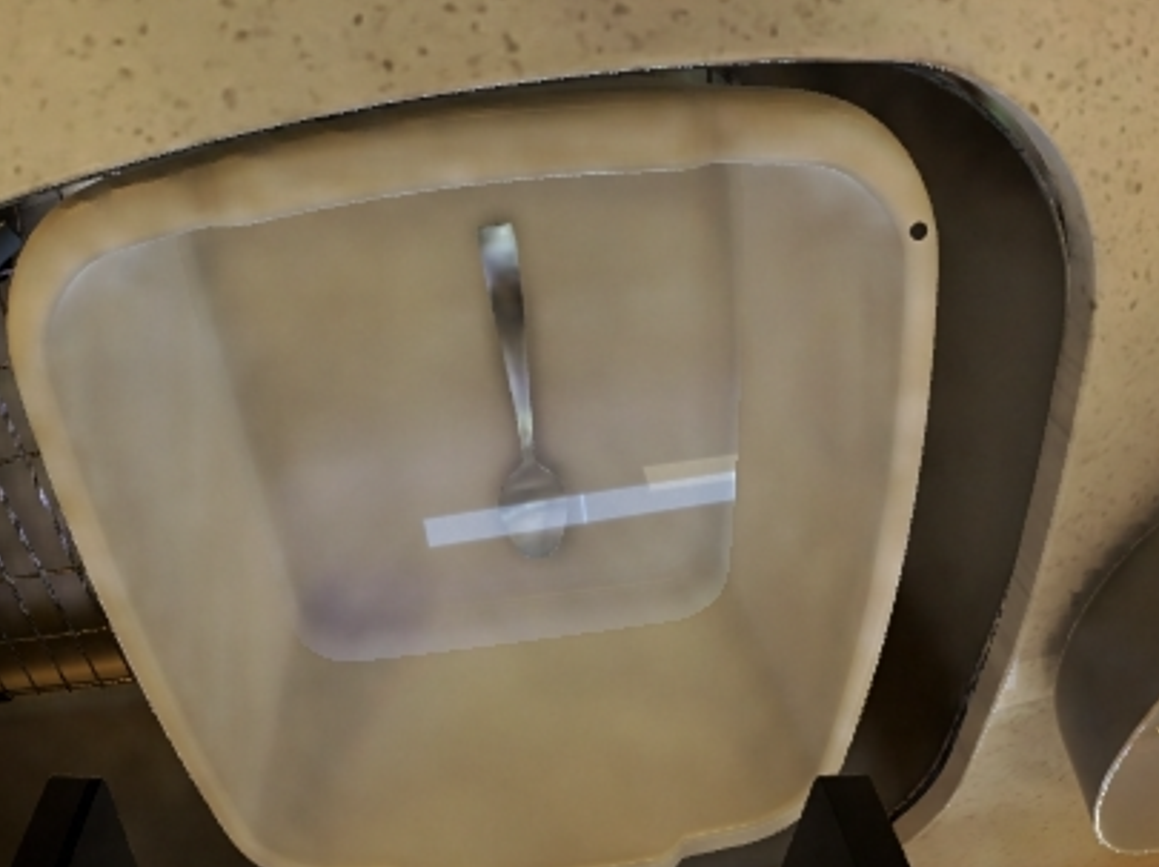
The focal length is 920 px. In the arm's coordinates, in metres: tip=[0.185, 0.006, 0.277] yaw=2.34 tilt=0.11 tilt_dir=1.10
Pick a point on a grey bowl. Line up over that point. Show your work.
Grey bowl: at (1143, 676)
Going straight down, the gripper lands at: (423, 156)
Error right in the picture ~ 0.247 m
Error up in the picture ~ -0.097 m
Picture right, in the arm's axes = (cos(yaw), sin(yaw)) = (cos(2.34), sin(2.34)) = (-0.696, 0.718)
Picture up, in the arm's axes = (-sin(yaw), cos(yaw)) = (-0.718, -0.696)
Move = error right * picture right + error up * picture up = 0.247 * (-0.696, 0.718) + (-0.097) * (-0.718, -0.696) = (-0.102, 0.245) m
New position = tip + move = (0.185, 0.006) + (-0.102, 0.245) = (0.083, 0.251) m
Length of the move = sqrt((-0.102)**2 + 0.245**2) = 0.265 m
Lined up before moving (within 0.02 m)? 0.265 >= 0.02, so no
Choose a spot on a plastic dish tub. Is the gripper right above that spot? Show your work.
Plastic dish tub: at (442, 482)
Going straight down, the gripper lands at: (423, 156)
Error right in the picture ~ 0.008 m
Error up in the picture ~ -0.172 m
Picture right, in the arm's axes = (cos(yaw), sin(yaw)) = (cos(2.34), sin(2.34)) = (-0.696, 0.718)
Picture up, in the arm's axes = (-sin(yaw), cos(yaw)) = (-0.718, -0.696)
Move = error right * picture right + error up * picture up = 0.008 * (-0.696, 0.718) + (-0.172) * (-0.718, -0.696) = (0.118, 0.125) m
New position = tip + move = (0.185, 0.006) + (0.118, 0.125) = (0.303, 0.131) m
Length of the move = sqrt(0.118**2 + 0.125**2) = 0.172 m
Lined up (within 0.02 m)? 0.172 >= 0.02, so no
